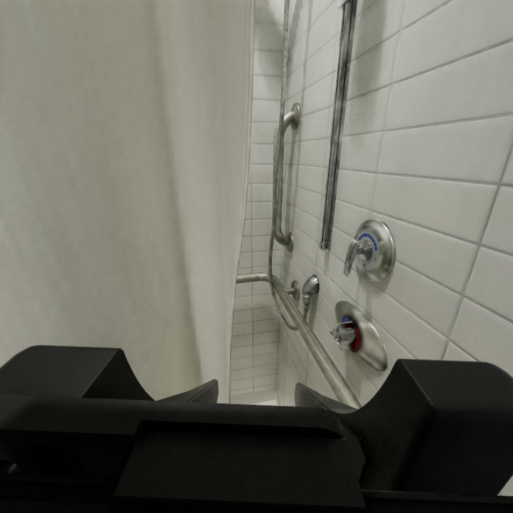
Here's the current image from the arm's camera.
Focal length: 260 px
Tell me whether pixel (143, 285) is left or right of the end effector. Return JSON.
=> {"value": "left"}
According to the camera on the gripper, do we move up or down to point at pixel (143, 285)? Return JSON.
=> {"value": "up"}
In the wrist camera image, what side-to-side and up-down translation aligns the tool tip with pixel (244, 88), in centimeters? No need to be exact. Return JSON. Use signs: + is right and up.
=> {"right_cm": -1, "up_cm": 16}
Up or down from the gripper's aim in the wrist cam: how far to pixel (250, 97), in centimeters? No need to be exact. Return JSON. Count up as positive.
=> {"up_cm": 15}
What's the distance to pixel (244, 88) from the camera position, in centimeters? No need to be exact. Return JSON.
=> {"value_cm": 13}
